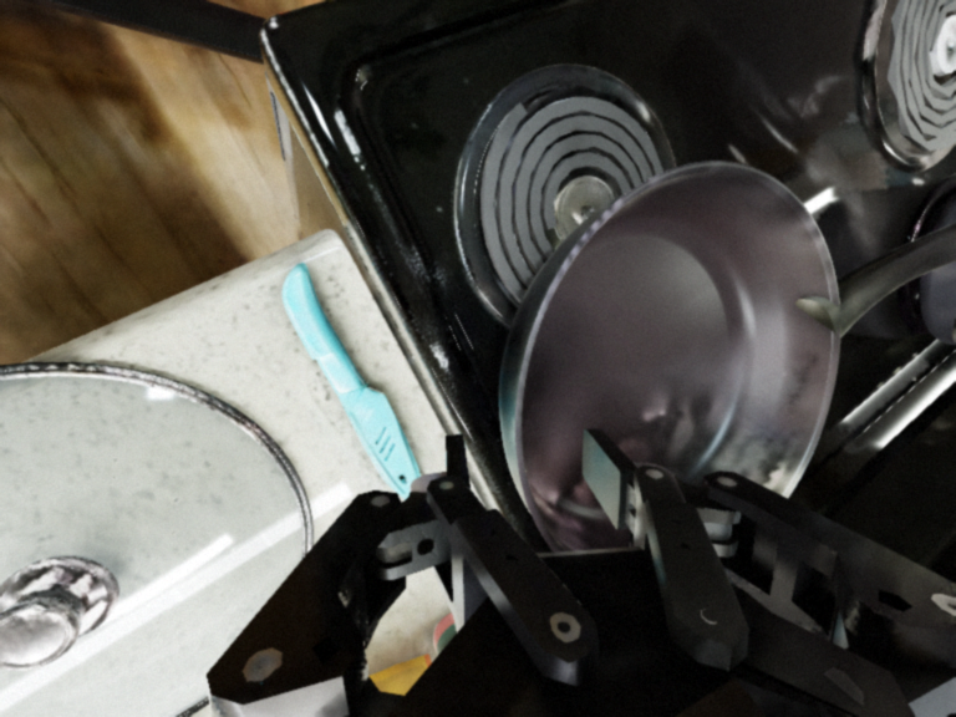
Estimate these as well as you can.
Whether the turquoise knife seen at (x=301, y=319) is to the gripper's right. Yes or no? Answer: no
Whether the surface at (x=260, y=329) is to the gripper's right. Yes or no? Answer: no
Whether the surface at (x=769, y=45) is to the gripper's right. Yes or no? Answer: yes
Whether the surface at (x=619, y=118) is to the gripper's right. Yes or no? Answer: yes
Going 200 mm along the direction the fingers point: short of the turquoise knife seen at (x=301, y=319) still? Yes or no? Answer: no
fingertips to the surface at (x=619, y=118), forward component along the tool axis only in mm? Answer: 137
